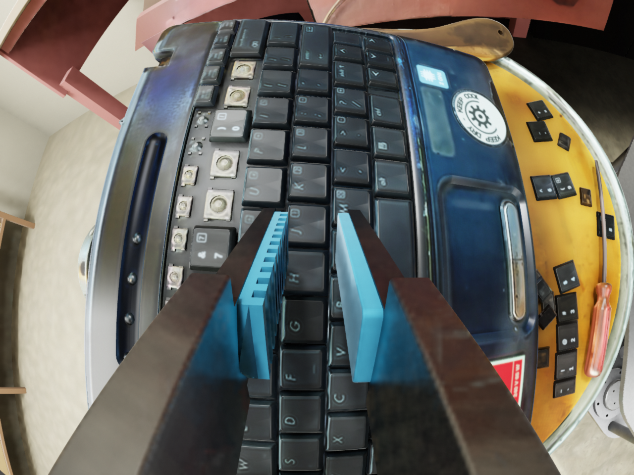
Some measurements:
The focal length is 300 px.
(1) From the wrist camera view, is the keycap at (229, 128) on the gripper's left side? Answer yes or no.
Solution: yes
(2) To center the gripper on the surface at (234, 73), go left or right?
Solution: left
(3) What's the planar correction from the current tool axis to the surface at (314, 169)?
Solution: right by 0.001 meters; up by 0.013 meters
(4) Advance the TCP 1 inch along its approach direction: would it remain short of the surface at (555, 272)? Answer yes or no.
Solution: yes
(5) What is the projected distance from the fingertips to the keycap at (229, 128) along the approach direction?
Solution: 0.051 meters
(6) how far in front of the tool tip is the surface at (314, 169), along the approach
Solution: 0.043 meters
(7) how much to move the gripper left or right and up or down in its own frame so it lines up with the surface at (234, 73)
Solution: left by 0.040 meters; up by 0.062 meters
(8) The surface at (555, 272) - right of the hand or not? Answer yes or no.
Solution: yes
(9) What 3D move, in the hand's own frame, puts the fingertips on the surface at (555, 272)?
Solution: right by 0.152 meters; down by 0.041 meters; forward by 0.041 meters
